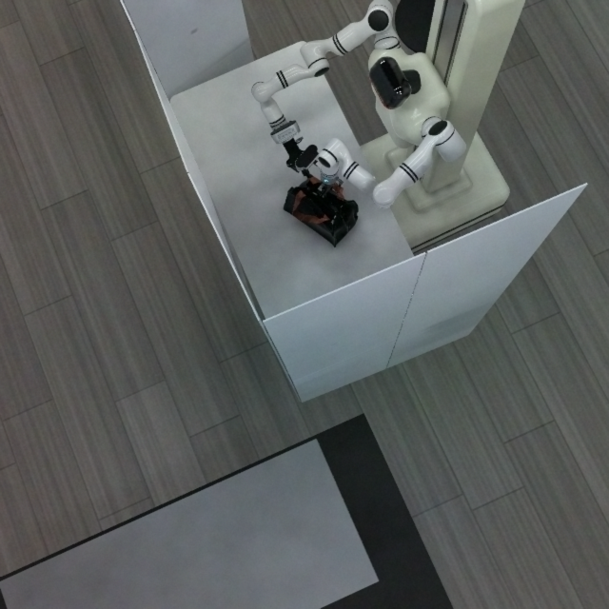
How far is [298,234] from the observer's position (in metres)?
2.98

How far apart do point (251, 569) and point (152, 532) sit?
36.5cm

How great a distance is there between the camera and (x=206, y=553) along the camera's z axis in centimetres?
275.5

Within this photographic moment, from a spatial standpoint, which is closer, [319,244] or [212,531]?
[212,531]

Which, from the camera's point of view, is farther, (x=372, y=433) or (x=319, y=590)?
(x=372, y=433)

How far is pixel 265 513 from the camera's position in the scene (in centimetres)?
277.4

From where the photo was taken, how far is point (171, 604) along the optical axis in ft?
8.94

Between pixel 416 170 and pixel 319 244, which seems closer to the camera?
pixel 416 170

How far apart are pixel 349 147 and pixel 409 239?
557mm

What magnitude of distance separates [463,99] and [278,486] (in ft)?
4.73

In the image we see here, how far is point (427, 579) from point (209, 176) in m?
1.90

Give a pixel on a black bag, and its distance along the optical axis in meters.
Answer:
(313, 218), 2.829 meters

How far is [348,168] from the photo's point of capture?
245.5 cm

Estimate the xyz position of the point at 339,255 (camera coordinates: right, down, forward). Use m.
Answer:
(0.128, -0.180, 2.959)

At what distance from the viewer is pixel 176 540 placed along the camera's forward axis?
9.086ft

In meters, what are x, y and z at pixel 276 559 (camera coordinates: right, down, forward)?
(-0.096, 0.866, 2.740)

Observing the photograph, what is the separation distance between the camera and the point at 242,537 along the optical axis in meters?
2.76

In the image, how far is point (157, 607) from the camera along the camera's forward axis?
2.73 meters
